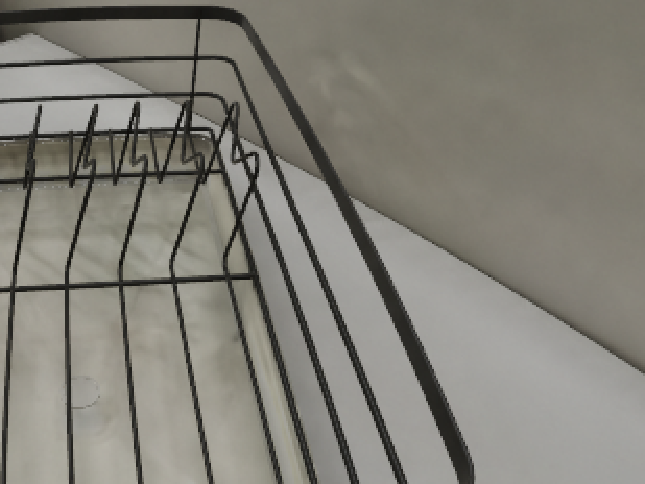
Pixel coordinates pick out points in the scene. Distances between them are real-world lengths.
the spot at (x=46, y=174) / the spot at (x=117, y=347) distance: 18 cm
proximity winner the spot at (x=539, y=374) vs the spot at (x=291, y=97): the spot at (x=291, y=97)
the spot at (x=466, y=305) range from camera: 49 cm
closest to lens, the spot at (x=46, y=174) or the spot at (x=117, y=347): the spot at (x=117, y=347)
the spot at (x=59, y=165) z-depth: 50 cm
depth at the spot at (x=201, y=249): 48 cm
